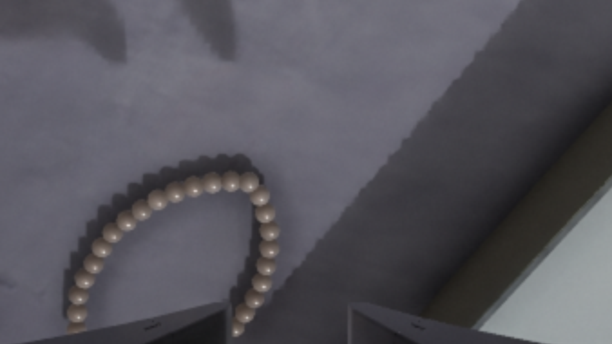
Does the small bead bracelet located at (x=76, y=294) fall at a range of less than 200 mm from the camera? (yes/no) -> No
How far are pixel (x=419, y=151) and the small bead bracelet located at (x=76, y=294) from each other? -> 105 mm
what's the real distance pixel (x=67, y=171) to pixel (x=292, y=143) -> 64 mm
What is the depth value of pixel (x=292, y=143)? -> 242 mm
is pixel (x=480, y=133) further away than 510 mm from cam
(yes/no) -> No
